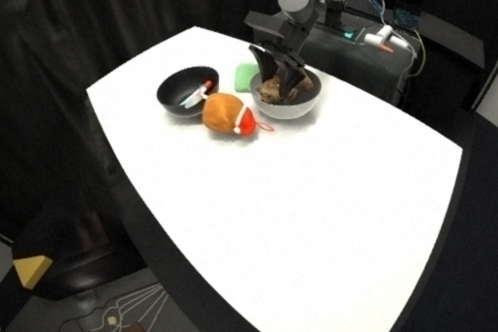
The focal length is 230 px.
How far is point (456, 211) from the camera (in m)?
1.139
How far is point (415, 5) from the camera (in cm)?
124.4
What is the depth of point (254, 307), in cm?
30.3
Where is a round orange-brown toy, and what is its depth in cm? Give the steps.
Position in the image: (238, 116)
Edges: (203, 106), (273, 129)
Apparent size = sqrt((273 - 203)**2 + (129 - 106)**2) = 74 px
Physical size ~ 16.3 cm
Depth = focal length * physical size / apparent size = 230 * 16.3 / 74 = 50.7 cm
